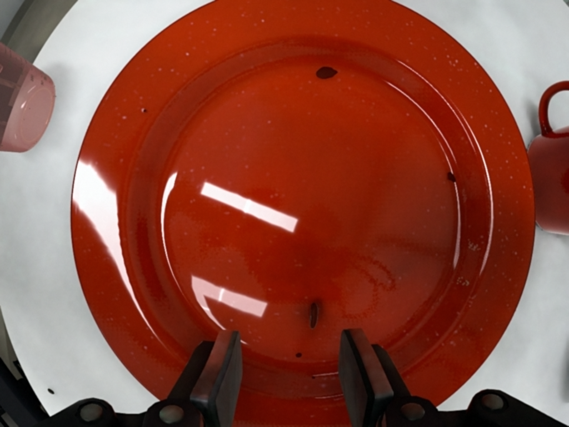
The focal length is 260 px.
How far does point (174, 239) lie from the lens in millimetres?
130

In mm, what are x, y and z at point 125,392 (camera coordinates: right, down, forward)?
(-122, 138, 144)

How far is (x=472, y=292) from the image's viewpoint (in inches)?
4.49

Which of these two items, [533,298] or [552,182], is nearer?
[552,182]

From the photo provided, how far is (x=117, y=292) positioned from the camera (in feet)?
0.369

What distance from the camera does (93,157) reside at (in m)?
0.109

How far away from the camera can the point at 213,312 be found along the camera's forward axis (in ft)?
0.429

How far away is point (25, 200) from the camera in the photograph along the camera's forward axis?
0.143 meters

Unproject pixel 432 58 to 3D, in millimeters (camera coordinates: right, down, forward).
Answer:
(79, -82, 109)

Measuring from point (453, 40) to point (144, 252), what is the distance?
20.4 cm

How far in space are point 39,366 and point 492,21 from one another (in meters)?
0.525

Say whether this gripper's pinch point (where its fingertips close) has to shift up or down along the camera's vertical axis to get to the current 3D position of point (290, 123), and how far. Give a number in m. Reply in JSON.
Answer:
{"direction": "up", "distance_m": 0.092}

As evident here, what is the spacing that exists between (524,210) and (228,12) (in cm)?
19.3

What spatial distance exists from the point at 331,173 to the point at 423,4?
0.528 ft

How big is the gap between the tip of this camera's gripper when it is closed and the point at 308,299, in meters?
0.042

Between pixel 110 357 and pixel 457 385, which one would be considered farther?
pixel 110 357

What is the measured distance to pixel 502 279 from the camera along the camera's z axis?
10.8 centimetres

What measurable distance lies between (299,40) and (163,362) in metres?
0.181

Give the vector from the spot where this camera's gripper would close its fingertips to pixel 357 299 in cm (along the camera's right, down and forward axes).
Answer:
(3.5, -0.4, 4.0)

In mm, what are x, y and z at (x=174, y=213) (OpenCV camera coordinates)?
(-58, 0, 130)

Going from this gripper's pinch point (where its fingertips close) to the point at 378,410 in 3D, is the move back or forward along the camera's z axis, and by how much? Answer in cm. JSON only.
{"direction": "back", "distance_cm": 3.8}

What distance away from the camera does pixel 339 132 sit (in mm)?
125

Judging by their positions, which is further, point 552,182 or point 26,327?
point 26,327

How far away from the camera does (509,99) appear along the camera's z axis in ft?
0.445

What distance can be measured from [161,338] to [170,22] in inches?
7.84
